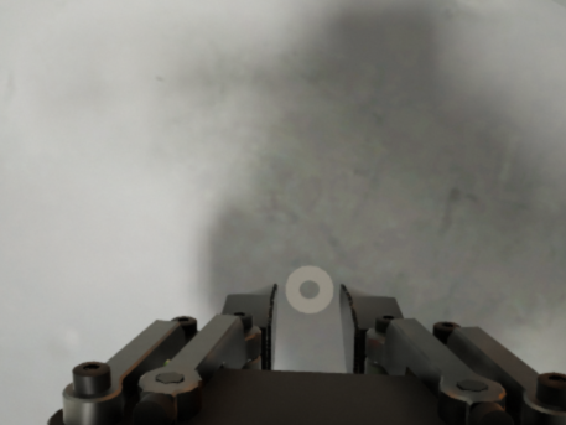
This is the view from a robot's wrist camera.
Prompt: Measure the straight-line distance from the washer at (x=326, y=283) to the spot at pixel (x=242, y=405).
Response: 117 mm

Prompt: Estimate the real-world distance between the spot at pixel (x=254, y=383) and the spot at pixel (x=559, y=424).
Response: 54 mm

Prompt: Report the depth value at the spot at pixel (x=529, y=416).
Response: 123 mm

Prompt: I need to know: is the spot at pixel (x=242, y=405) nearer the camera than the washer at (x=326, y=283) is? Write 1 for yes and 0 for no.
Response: 1

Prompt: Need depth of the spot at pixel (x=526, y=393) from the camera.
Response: 126 mm

